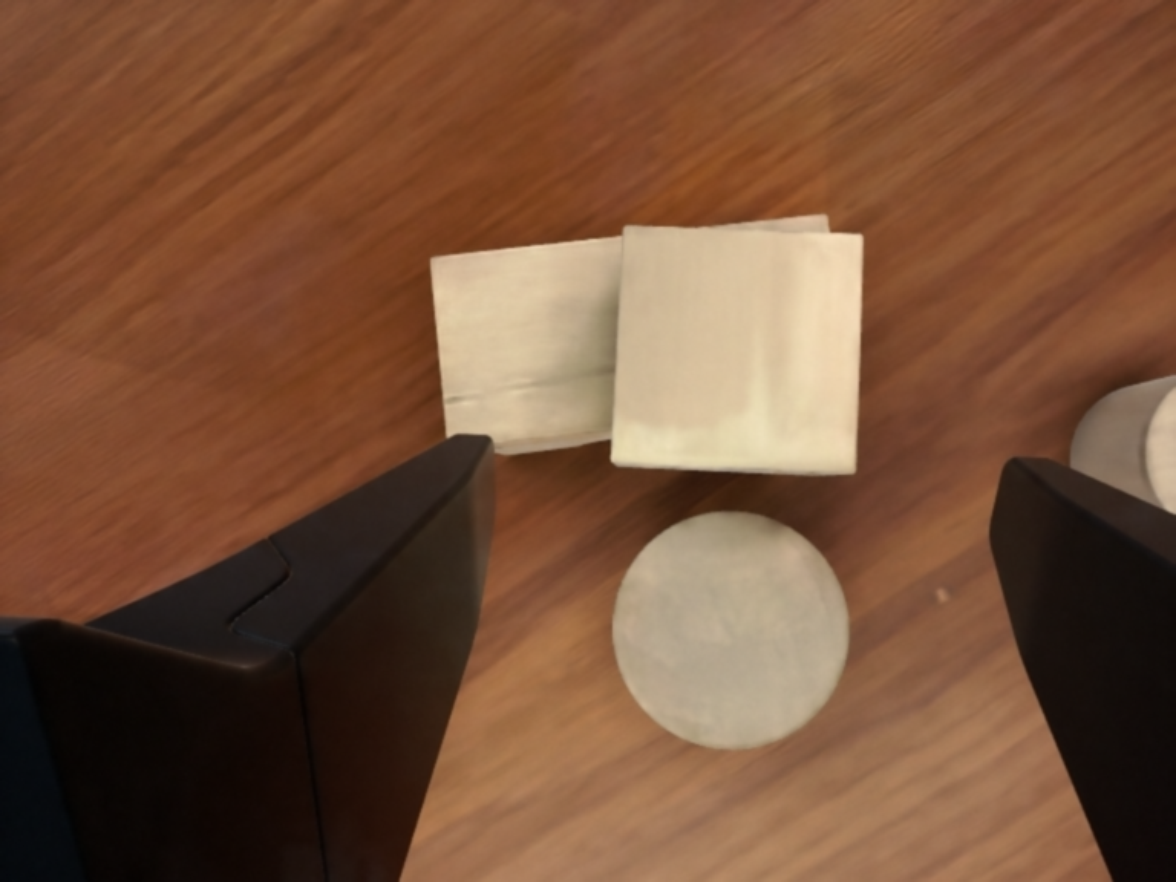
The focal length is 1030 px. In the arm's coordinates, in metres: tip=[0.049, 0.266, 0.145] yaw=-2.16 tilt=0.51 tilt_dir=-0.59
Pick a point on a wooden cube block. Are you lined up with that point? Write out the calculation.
Wooden cube block: pixel (731, 371)
Going straight down, the gripper lands at: (696, 491)
Offset right in the picture ≈ -0.001 m
Offset up in the picture ≈ 0.015 m
Picture right, in the arm's axes = (cos(yaw), sin(yaw)) = (cos(-2.16), sin(-2.16)) = (-0.556, -0.831)
Picture up, in the arm's axes = (-sin(yaw), cos(yaw)) = (0.831, -0.556)
Move = offset right · picture right + offset up · picture up = -0.001 · (-0.556, -0.831) + 0.015 · (0.831, -0.556) = (0.013, -0.008) m
Target = tip + move = (0.049, 0.266) + (0.013, -0.008) = (0.062, 0.258) m
Distance to move = √(0.013² + (-0.008)²) = 0.015 m
Lined up (within 0.02 m)? 0.015 < 0.02, so yes
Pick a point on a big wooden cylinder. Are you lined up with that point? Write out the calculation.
Big wooden cylinder: pixel (735, 653)
Going straight down, the gripper lands at: (696, 491)
Offset right in the picture ≈ 0.002 m
Offset up in the picture ≈ -0.021 m
Picture right, in the arm's axes = (cos(yaw), sin(yaw)) = (cos(-2.16), sin(-2.16)) = (-0.556, -0.831)
Picture up, in the arm's axes = (-sin(yaw), cos(yaw)) = (0.831, -0.556)
Move = offset right · picture right + offset up · picture up = 0.002 · (-0.556, -0.831) + (-0.021) · (0.831, -0.556) = (-0.019, 0.010) m
Target = tip + move = (0.049, 0.266) + (-0.019, 0.010) = (0.030, 0.276) m
Distance to move = √((-0.019)² + 0.010²) = 0.021 m
Lined up (within 0.02 m)? 0.021 ≥ 0.02, so no
